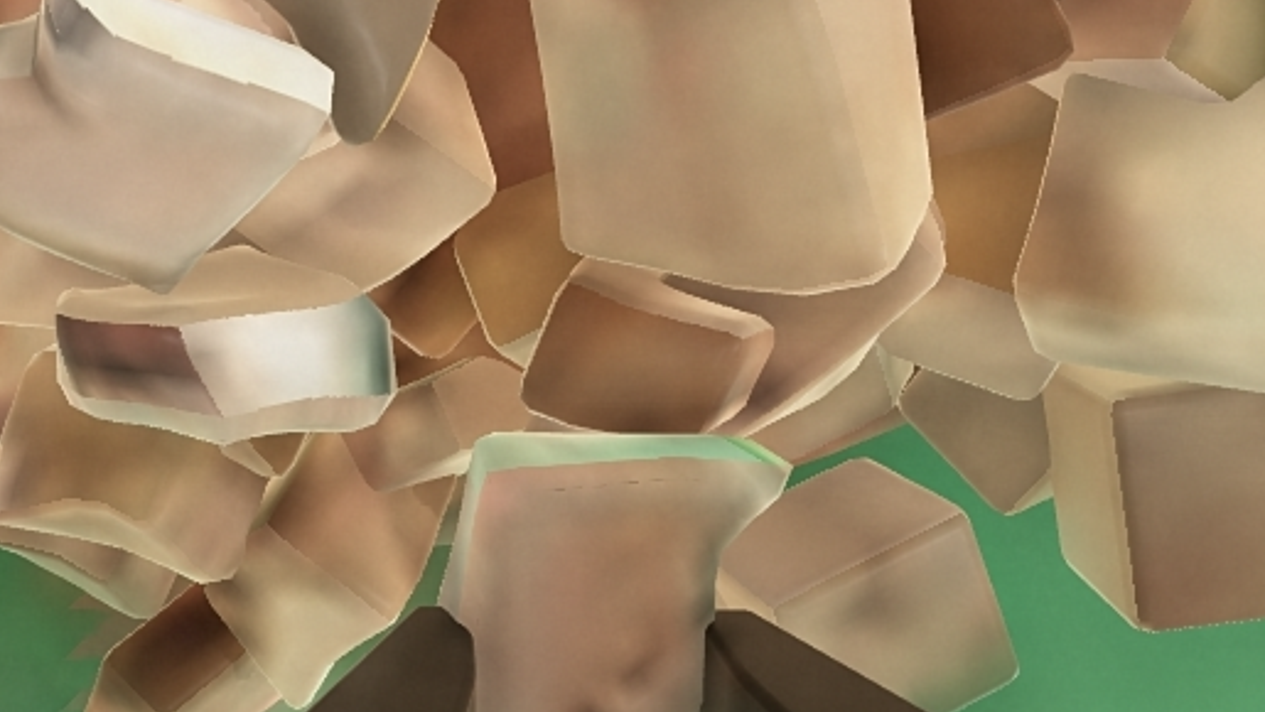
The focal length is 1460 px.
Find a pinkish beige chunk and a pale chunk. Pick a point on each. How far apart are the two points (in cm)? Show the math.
Pinkish beige chunk: pixel (627, 573), depth ≈ 9.9 cm
Pale chunk: pixel (124, 344), depth ≈ 10.7 cm
Offset across the image ≈ 3.9 cm
Depth offset = 10.7 − 9.9 = 0.8 cm
Straight-line distance = √(offset across the image² + depth offset²) = √(3.9² + 0.8²) = 4.0 cm
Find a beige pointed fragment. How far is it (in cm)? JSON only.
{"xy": [182, 121], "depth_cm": 9.1}
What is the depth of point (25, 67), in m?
0.092
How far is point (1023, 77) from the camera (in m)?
0.116
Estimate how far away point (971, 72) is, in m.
0.117
